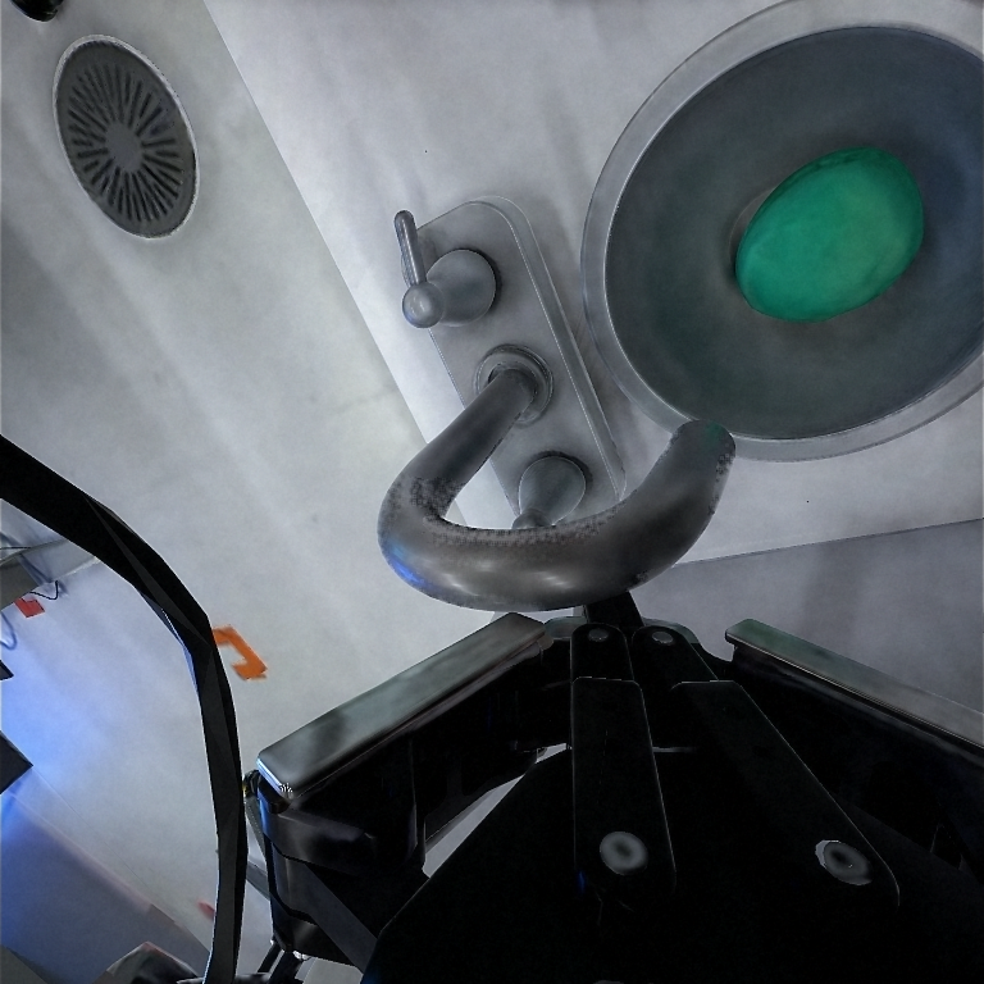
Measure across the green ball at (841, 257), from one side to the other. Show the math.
True span ≈ 5.9 cm
Edge pixels: (788, 176), (871, 301)
Apparent span = √((871 - 788)² + (301 - 176)²) = 150 px
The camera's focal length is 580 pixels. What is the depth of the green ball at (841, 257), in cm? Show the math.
Depth = focal length × true span / apparent span = 580 × 5.9 / 150 = 22.8 cm
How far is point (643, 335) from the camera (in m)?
0.275
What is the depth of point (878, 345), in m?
0.258
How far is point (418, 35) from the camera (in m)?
0.226
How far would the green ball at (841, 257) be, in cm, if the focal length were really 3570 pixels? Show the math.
Depth = focal length × true span / apparent span = 3570 × 5.9 / 150 = 140.4 cm
